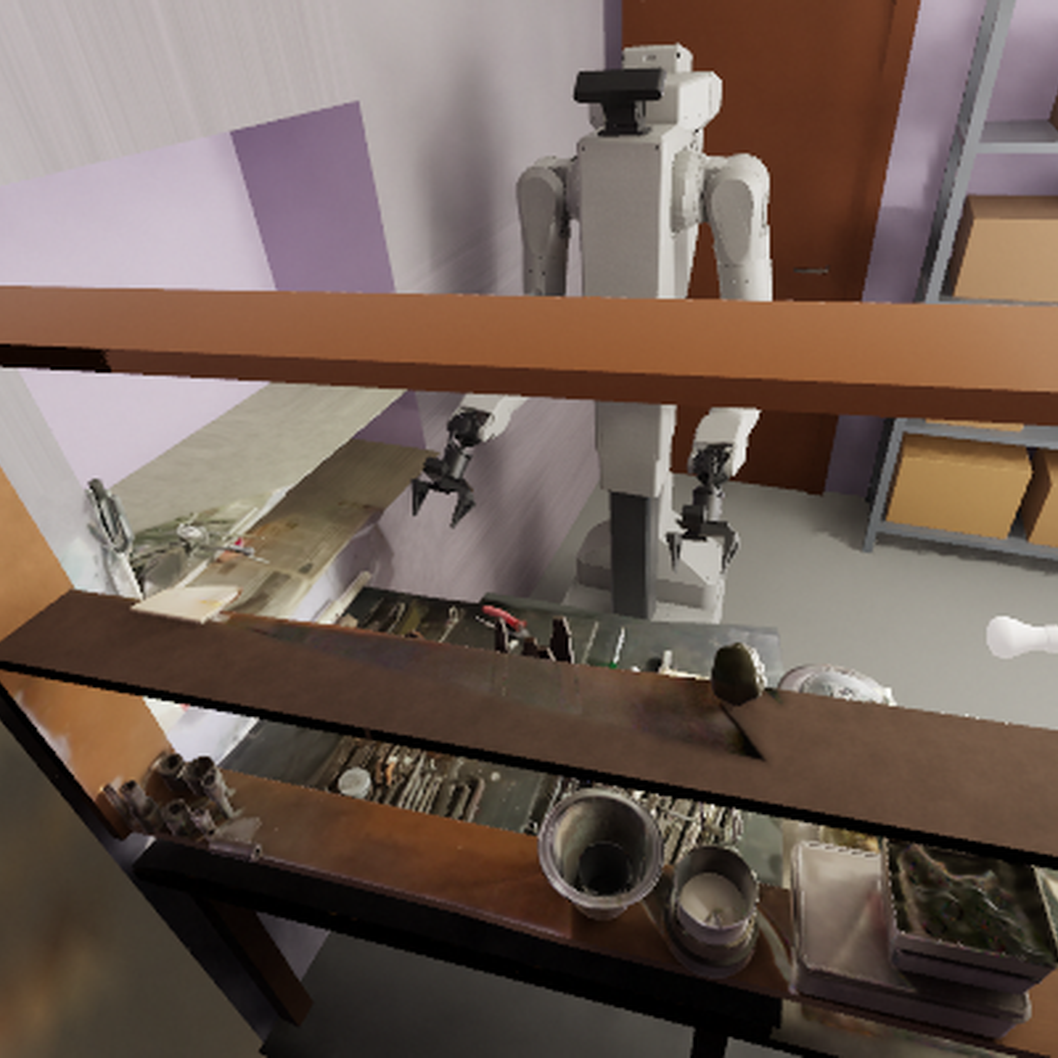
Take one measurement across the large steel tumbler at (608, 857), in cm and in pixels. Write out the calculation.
True span ≈ 15.9 cm
Edge pixels: (555, 804), (645, 893)
Span in pixels = √((645 - 555)² + (893 - 804)²) = 127 px
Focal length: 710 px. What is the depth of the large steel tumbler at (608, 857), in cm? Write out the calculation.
Distance from the camera = focal length · true span / span in pixels = 710 · 15.9 / 127 = 88.9 cm
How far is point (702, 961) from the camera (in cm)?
87.3
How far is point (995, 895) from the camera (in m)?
0.802
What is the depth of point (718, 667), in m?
0.724
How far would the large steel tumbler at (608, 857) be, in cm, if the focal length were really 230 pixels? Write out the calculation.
Distance from the camera = focal length · true span / span in pixels = 230 · 15.9 / 127 = 28.8 cm
